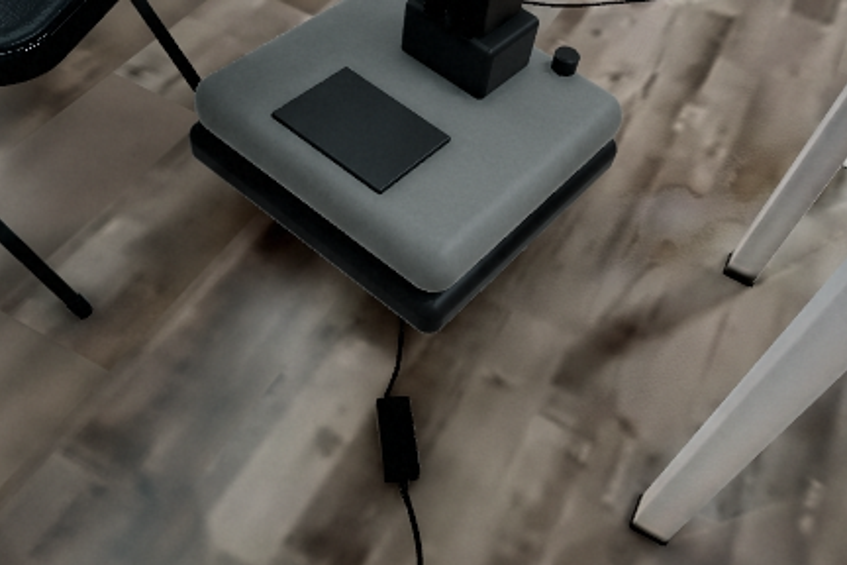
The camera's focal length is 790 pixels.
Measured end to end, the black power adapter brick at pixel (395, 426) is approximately 4.5 inches.
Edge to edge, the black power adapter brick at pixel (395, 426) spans 1.9 inches.
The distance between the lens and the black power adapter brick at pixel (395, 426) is 40.8 inches.
